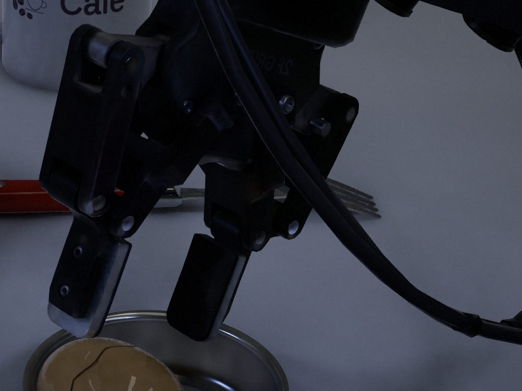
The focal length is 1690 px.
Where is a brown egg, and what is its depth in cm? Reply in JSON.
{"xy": [60, 375], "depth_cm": 60.7}
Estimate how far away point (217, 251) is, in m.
0.62
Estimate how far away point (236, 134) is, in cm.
59.3
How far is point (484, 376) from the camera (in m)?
0.69
